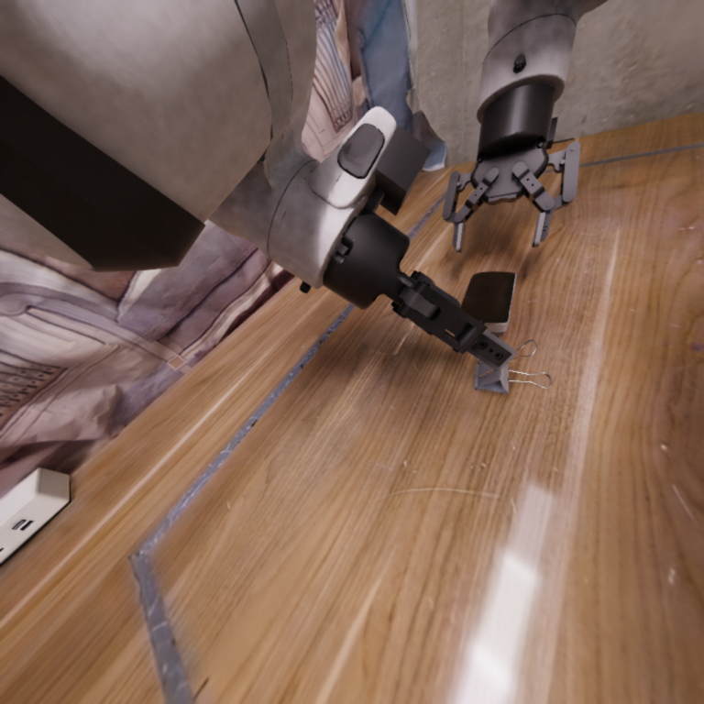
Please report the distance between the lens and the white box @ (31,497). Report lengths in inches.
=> 13.0 in.
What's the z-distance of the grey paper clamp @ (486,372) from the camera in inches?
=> 10.5 in.
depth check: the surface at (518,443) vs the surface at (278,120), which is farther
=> The surface at (518,443).
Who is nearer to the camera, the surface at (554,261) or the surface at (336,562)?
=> The surface at (336,562).
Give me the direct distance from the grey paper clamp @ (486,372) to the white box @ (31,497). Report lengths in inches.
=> 25.1 in.
